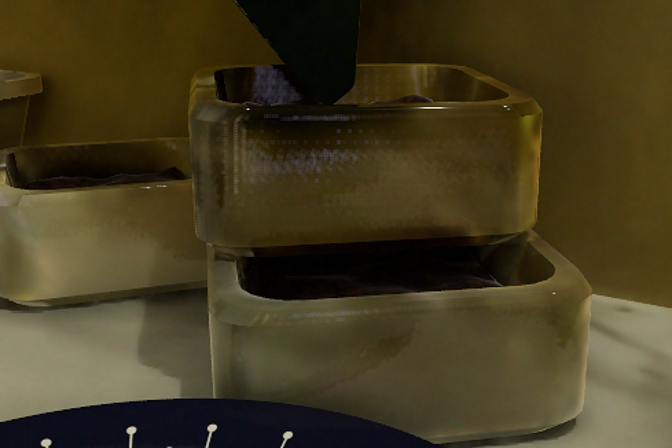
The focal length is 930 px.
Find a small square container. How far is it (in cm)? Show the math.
Location: (276, 149)
Endpoints: (191, 161), (540, 158)
Span in the image = √((540 - 191)² + (161 - 158)²) = 349 px
Physical span ≈ 8.8 cm
Depth = focal length · physical span / span in the image = 930 · 8.8 / 349 = 23.4 cm
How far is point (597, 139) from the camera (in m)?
0.311
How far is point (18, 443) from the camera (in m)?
0.188
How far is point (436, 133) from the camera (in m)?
0.232
